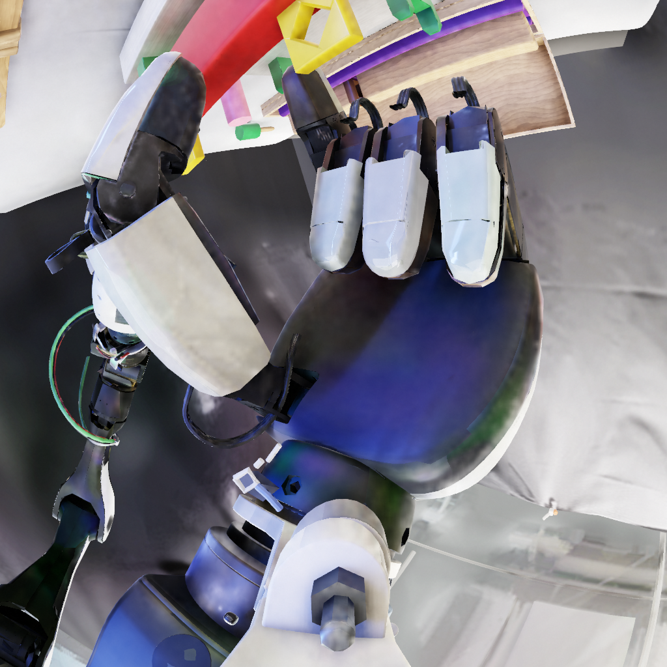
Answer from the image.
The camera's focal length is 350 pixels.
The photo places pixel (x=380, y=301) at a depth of 11.5 centimeters.
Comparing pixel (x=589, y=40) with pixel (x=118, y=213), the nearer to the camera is pixel (x=118, y=213).
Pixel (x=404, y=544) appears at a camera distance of 8.2 centimeters.
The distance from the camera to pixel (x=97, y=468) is 38.0 centimeters.
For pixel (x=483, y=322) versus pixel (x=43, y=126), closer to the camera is pixel (x=483, y=322).
